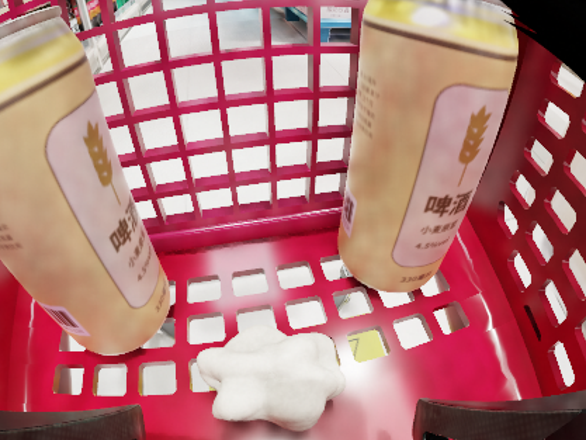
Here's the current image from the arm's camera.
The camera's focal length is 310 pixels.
**lateral/vertical alignment correction for pixel x=335, y=130
I need it in centimeters. Reply in plain English.**
To line the gripper up with pixel x=335, y=130, it should move 3.5 cm right and 11.6 cm up.

**Pixel x=33, y=343: still ahead of the fingertips after they advance 10 cm in the direction they face?**
Nope.

**sideways move needed to align with pixel x=33, y=343? I need it in centimeters. Reply in plain English.**
The side offset from the fingertips to pixel x=33, y=343 works out to 14.5 cm left.

**What's the forward offset of pixel x=335, y=130 from the fingertips along the tool axis? I need it in centimeters. Reply in plain English.**
The approach depth from the fingertips to pixel x=335, y=130 is about 7.9 cm.

